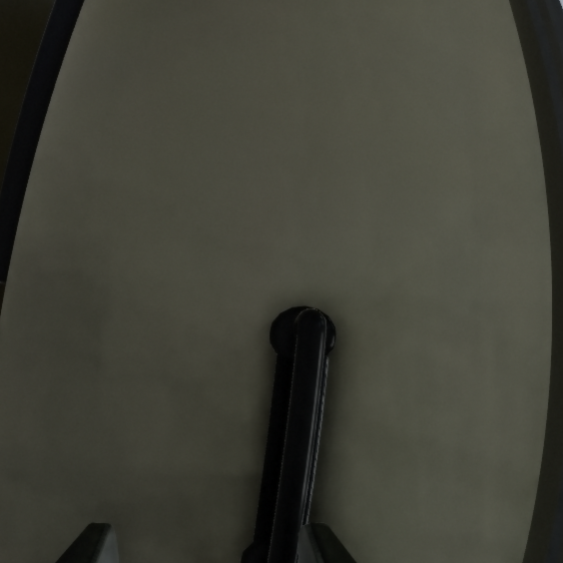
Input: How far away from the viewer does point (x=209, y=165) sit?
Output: From the lens, point (x=209, y=165) is about 5.4 in away.
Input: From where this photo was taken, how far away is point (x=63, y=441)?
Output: The camera is separated from point (x=63, y=441) by 5.0 in.
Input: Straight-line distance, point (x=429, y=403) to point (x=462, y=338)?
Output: The straight-line distance between point (x=429, y=403) and point (x=462, y=338) is 0.7 in.
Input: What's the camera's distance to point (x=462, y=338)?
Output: The camera is separated from point (x=462, y=338) by 4.6 in.
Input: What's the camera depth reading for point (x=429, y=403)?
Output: In camera coordinates, point (x=429, y=403) has a depth of 4.5 in.
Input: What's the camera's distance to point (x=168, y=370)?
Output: In this image, the depth of point (x=168, y=370) is roughly 5.0 in.
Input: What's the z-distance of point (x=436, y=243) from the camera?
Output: Relative to the camera, point (x=436, y=243) sits at a depth of 4.8 in.
